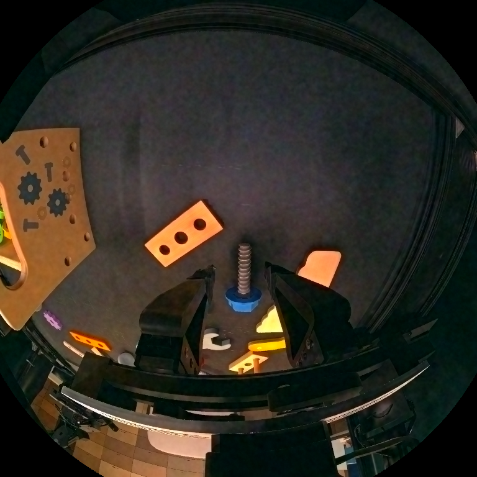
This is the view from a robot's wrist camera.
1. If the jaws kept going straight ahead, would they pass within 2.9 cm of the short strip at pixel (169, 230)?
nope
2. If the jaws kept going straight ahead, would they pass within 3.8 cm of the spot at (326, 228)?
nope
3. If the jaws kept going straight ahead, would they pass within 5 cm of the spot at (363, 178)?
nope
4. left or right to line up w/ the orange strip at pixel (100, 345)?
Left, no doubt.
5. how far is the spot at (373, 96) off the gripper centerline, left or right?
Estimate: 12 cm to the right.
